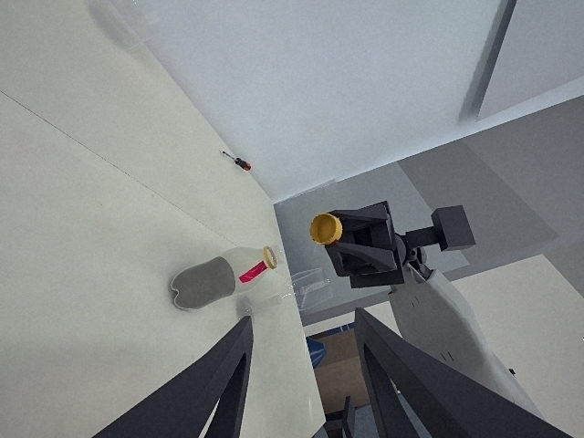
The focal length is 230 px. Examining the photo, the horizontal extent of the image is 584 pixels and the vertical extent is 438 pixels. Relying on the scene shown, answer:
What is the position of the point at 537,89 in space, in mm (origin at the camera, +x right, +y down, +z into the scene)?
(924, -487, 861)

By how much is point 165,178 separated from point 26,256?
0.746 ft

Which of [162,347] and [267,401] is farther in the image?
[267,401]

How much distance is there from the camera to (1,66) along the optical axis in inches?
8.62

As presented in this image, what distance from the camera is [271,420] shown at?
40.0 cm

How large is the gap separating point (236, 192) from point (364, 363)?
634 millimetres

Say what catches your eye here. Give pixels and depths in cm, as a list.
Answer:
- clear wine glass (304, 287): 40.3 cm
- yellow bottle cap (325, 234): 22.6 cm

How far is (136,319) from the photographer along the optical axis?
245 millimetres

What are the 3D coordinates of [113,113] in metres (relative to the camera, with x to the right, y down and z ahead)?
(-0.260, -0.154, 0.333)

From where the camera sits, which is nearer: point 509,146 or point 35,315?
point 35,315

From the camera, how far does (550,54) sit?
75.7 cm

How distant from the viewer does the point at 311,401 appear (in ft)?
1.942

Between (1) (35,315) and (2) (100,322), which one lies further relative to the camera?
(2) (100,322)

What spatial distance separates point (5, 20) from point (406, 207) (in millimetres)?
1066

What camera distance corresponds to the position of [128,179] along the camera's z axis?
31.1 cm

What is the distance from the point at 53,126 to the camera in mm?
243

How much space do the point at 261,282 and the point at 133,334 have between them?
1.196 feet

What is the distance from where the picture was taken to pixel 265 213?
87.6 centimetres
